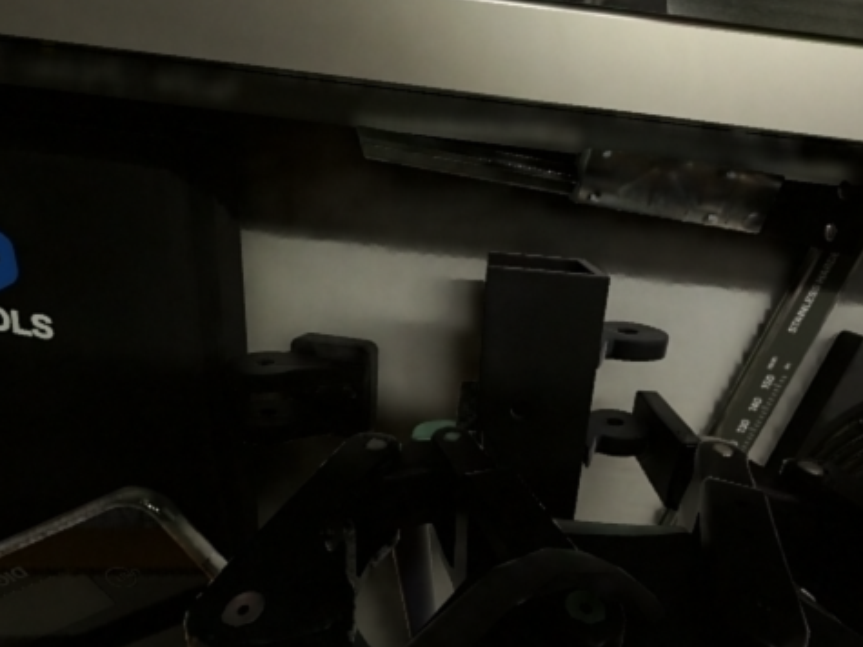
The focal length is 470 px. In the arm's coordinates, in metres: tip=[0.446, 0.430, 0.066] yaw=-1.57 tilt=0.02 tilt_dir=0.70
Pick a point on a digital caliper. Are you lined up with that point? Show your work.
Digital caliper: pixel (800, 320)
Spot straight below the gripper: (545, 382)
Offset right in the picture ≈ 0.089 m
Offset up in the picture ≈ 0.033 m
Picture right, in the arm's axes = (cos(yaw), sin(yaw)) = (cos(-1.57), sin(-1.57)) = (0.001, -1.000)
Picture up, in the arm's axes = (-sin(yaw), cos(yaw)) = (1.000, 0.001)
Move = offset right × picture right + offset up × picture up = 0.089 × (0.001, -1.000) + 0.033 × (1.000, 0.001) = (0.033, -0.089) m
New position = tip + move = (0.446, 0.430) + (0.033, -0.089) = (0.479, 0.341) m
Distance to move = √(0.033² + (-0.089)²) = 0.095 m
Lined up (within 0.02 m)? 0.095 ≥ 0.02, so no
